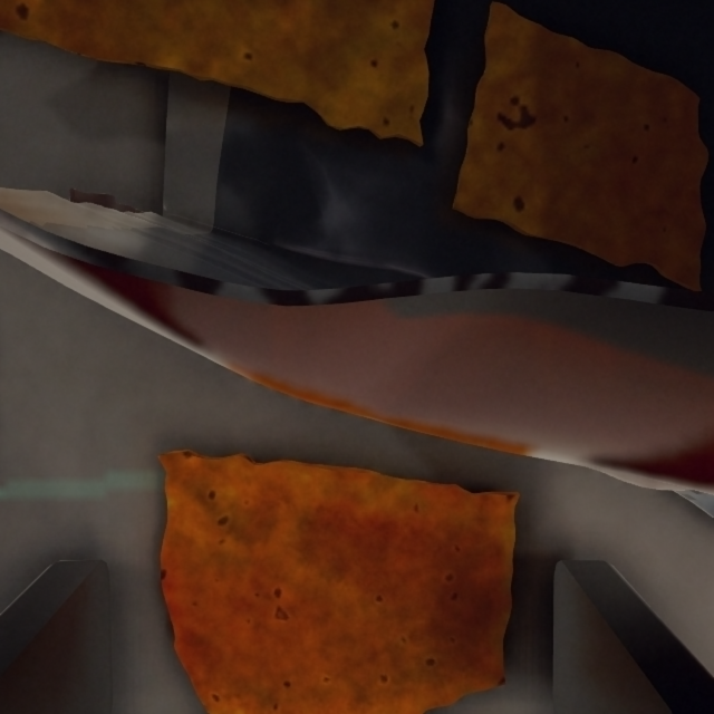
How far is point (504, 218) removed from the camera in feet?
0.302

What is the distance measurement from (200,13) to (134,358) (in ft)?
0.132

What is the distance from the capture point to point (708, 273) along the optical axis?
9.8 centimetres

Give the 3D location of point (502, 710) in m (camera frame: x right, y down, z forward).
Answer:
(0.018, 0.045, 0.105)

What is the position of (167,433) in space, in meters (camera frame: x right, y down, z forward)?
(-0.023, 0.009, 0.101)

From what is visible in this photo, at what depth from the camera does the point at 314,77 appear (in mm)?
87

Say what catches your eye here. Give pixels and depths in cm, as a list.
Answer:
- orange chip [273,551]: 10.0 cm
- corn chip [597,163]: 9.1 cm

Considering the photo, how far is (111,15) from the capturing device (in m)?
0.082

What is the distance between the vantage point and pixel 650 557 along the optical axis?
4.04 inches

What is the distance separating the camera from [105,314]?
100 millimetres

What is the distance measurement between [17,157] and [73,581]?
50 mm

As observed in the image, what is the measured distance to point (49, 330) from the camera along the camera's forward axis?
100 millimetres

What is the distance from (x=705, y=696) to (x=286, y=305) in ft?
0.201

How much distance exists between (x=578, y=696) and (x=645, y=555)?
0.022 metres

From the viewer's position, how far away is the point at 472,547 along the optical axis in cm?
9.8

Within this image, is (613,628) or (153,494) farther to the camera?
(153,494)

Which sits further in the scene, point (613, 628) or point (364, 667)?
point (364, 667)

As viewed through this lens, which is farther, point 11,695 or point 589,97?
point 589,97
